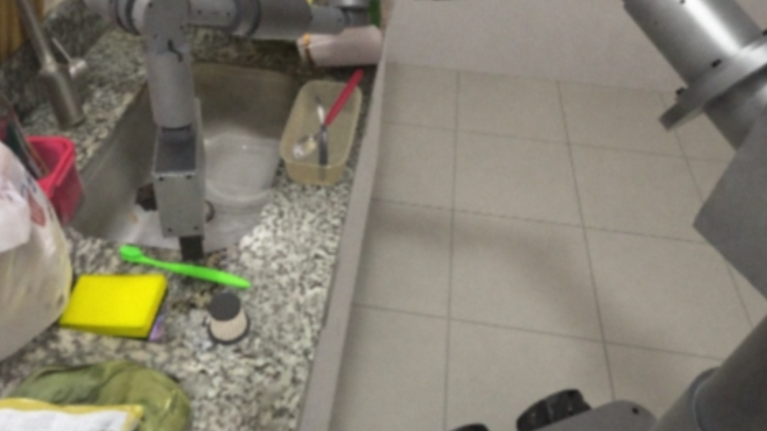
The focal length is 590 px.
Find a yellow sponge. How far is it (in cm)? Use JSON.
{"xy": [139, 306], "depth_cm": 68.3}
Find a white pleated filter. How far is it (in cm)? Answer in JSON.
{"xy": [232, 321], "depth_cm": 67.3}
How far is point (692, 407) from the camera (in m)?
0.700
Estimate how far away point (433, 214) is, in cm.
206.9
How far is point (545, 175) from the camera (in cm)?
223.1
